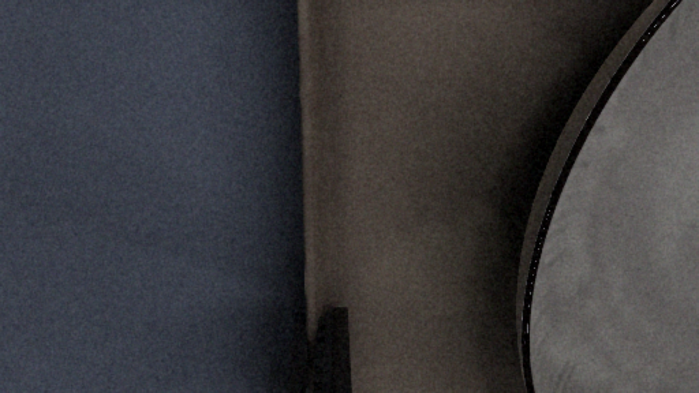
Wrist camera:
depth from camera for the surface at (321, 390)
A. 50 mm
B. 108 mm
B
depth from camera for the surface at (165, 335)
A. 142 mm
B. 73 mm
A
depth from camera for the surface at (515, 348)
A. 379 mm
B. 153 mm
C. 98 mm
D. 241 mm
B
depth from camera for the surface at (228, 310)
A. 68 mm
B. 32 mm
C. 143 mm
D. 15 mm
C
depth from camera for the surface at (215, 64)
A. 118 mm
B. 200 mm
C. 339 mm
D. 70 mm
A
